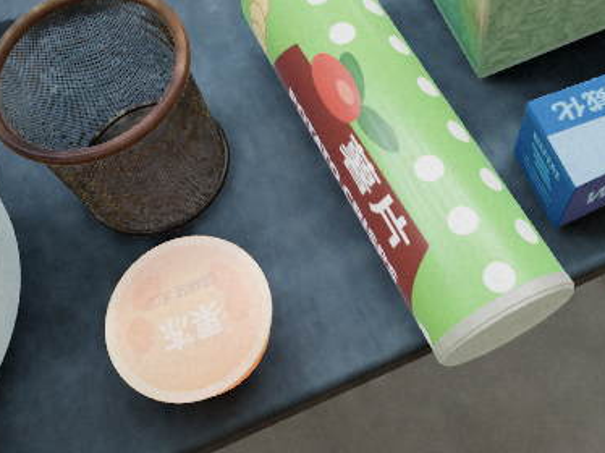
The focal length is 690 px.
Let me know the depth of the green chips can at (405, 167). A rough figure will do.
Depth: 12 inches.
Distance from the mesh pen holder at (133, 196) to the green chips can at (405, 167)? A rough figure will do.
Around 5 inches, point to point.
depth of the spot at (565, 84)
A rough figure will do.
Roughly 15 inches from the viewpoint.
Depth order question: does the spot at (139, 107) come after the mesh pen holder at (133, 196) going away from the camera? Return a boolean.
true
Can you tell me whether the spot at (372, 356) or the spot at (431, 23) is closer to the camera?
I'd say the spot at (372, 356).
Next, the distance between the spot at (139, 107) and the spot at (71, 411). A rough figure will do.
roughly 7 inches
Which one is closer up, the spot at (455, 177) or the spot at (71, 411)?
The spot at (455, 177) is the nearer one.
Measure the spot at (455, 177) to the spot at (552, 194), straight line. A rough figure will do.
3 inches
